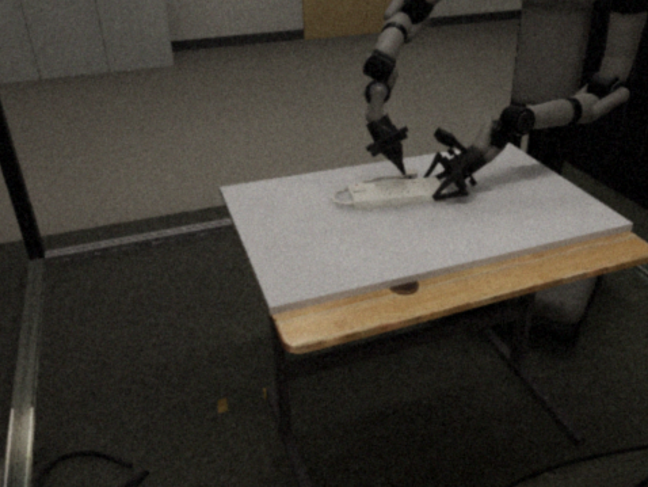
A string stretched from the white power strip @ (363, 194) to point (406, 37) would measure 1.4 ft.
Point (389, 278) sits 3.9 ft from the camera.
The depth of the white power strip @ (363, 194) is 4.7 ft.
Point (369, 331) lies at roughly 3.6 ft from the camera.
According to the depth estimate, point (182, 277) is 7.5 ft from the camera.
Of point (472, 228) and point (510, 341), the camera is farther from point (510, 341).
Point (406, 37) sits 5.0 ft from the camera.
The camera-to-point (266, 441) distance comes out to 5.4 ft.
